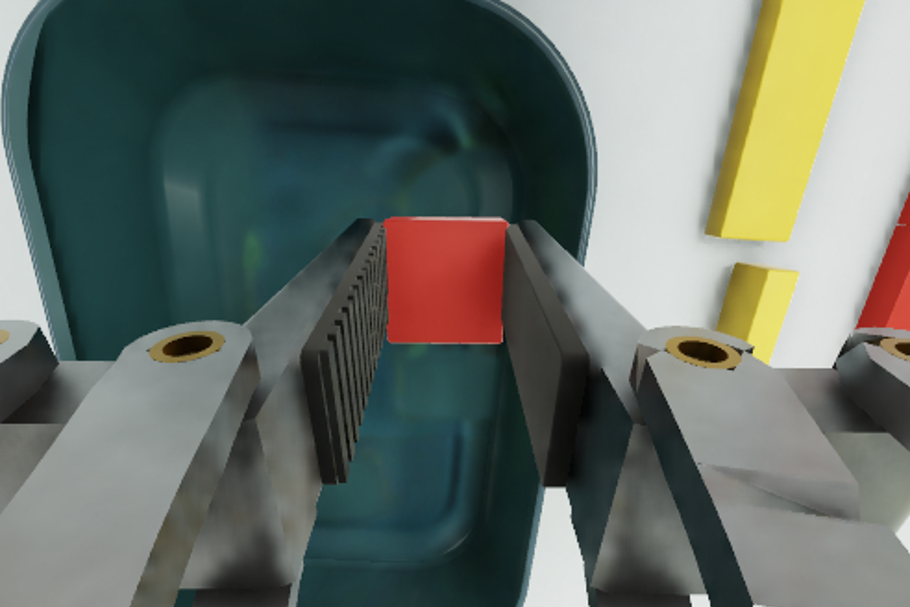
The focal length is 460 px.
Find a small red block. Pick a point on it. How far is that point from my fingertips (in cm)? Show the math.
Where the fingertips would meet: at (445, 267), depth ≈ 10.9 cm
Small red block: at (441, 300), depth ≈ 10.6 cm
Ahead = object depth - fingertip depth = 10.6 - 10.9 = -0.3 cm
Right of the fingertips ≈ -0.1 cm
Down from the fingertips ≈ 0.8 cm
Straight-line distance = √(ahead² + right² + down²) = √((-0.3)² + (-0.1)² + 0.8²) = 0.9 cm
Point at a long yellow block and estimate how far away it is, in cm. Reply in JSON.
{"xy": [796, 80], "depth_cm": 15.9}
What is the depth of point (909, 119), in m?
0.17
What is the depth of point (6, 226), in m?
0.19
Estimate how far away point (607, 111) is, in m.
0.17
